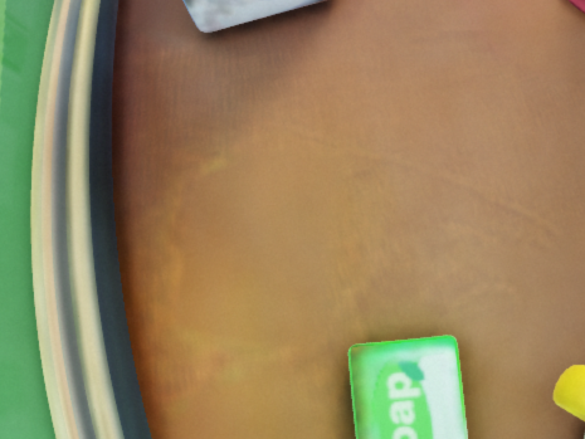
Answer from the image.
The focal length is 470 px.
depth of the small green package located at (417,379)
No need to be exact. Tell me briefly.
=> I'd say 18 cm.
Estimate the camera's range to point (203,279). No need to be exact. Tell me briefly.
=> I'd say 24 cm.
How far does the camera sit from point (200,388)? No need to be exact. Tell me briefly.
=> I'd say 22 cm.
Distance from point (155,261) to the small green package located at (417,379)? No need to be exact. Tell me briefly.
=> Looks like 15 cm.
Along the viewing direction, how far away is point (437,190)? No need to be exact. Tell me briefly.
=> It's 22 cm away.
